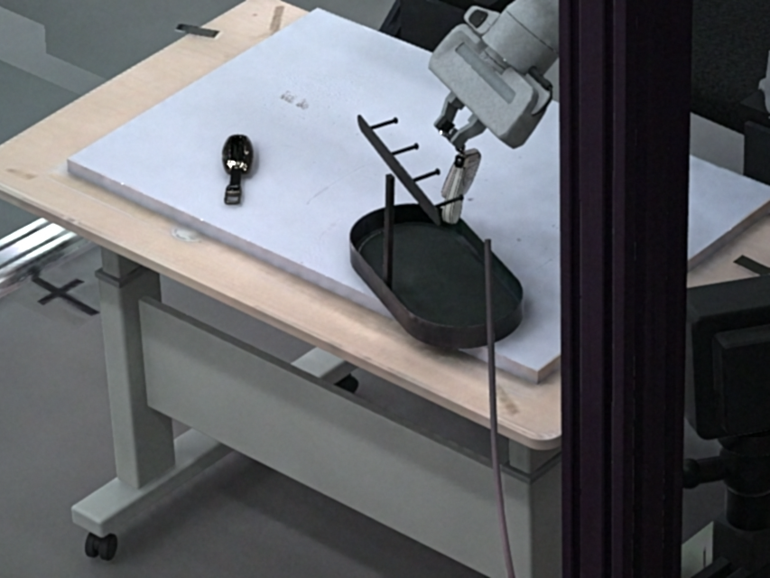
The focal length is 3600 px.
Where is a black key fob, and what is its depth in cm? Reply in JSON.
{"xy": [244, 163], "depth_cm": 471.2}
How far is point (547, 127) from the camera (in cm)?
478.3
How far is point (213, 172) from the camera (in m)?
4.73
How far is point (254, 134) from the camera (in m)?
4.80
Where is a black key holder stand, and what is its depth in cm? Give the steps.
Location: (429, 289)
Opposite edges: (349, 234), (471, 230)
Apparent size = √((471 − 349)² + (234 − 230)²) = 122 px
True size ≈ 15.5 cm
Distance from the camera = focal length × true size / apparent size = 3600 × 15.5 / 122 = 457.4 cm
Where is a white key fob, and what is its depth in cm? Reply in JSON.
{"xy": [453, 187], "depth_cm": 444.6}
